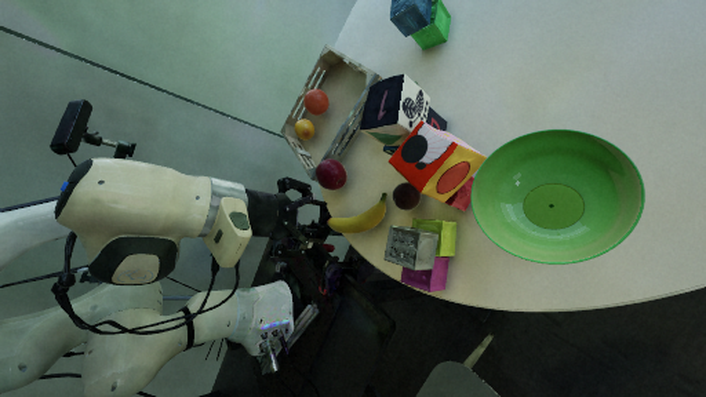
<question>From this vantage point, how far off is the yellow banana at (367, 217)?
a. 283 millimetres
b. 1769 millimetres
c. 521 millimetres
d. 960 millimetres</question>
<answer>c. 521 millimetres</answer>
<question>What's the distance from my viewpoint to the gray block at (408, 241)?
a. 581 millimetres
b. 222 millimetres
c. 137 millimetres
d. 359 millimetres</question>
<answer>d. 359 millimetres</answer>
<question>Less than 100 millimetres between the lens and pixel (687, 62)?
a. Yes
b. No</question>
<answer>b. No</answer>
